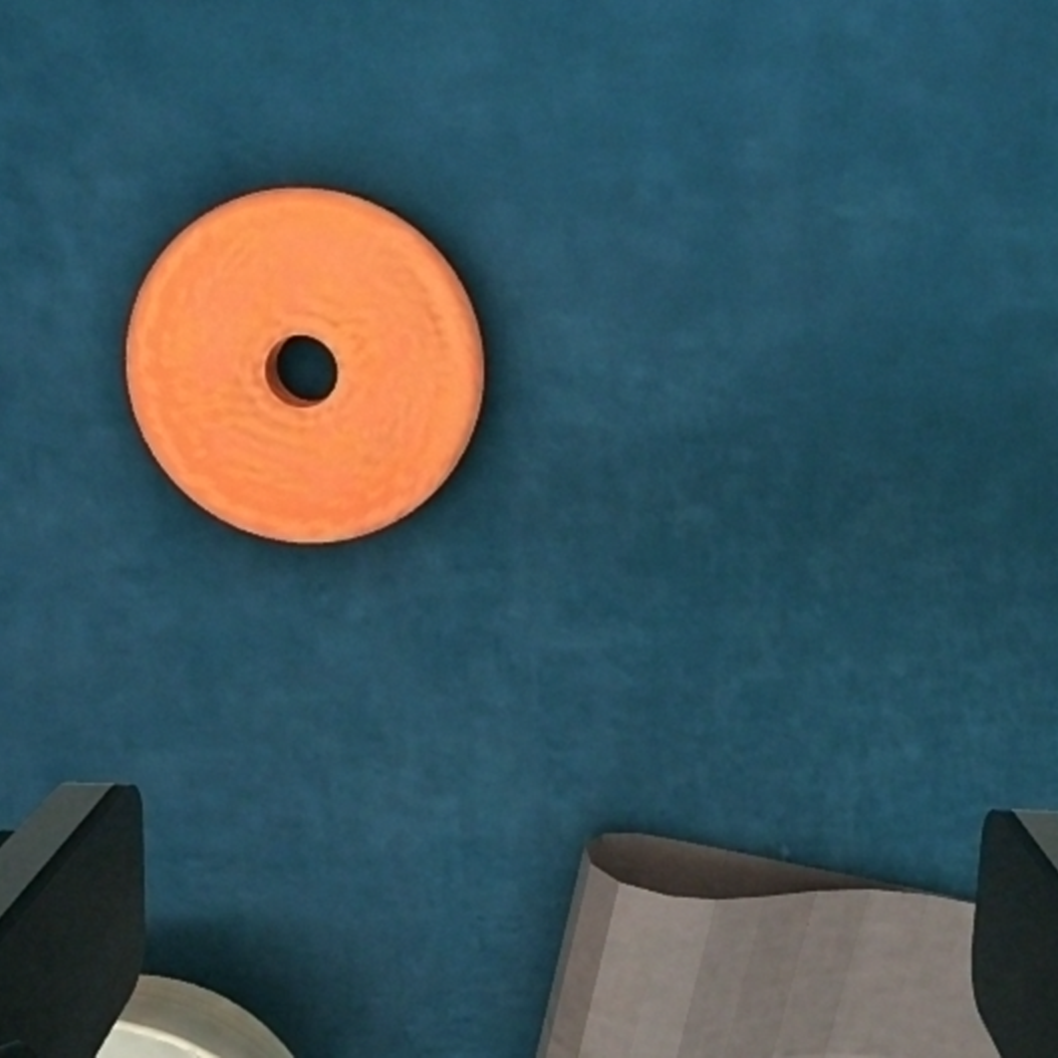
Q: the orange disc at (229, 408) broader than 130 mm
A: No.
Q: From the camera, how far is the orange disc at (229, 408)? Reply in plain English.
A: Roughly 338 mm.
